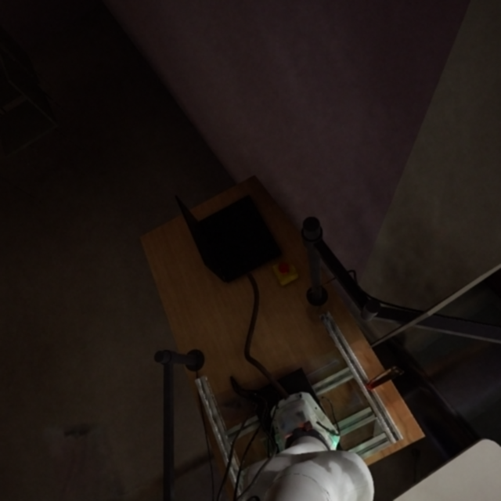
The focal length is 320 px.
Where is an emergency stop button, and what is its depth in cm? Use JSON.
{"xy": [286, 269], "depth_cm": 110.4}
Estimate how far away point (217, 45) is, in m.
0.776
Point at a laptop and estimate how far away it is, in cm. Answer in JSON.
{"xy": [240, 255], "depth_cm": 122.4}
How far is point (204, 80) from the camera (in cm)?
114.3
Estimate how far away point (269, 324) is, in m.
1.130
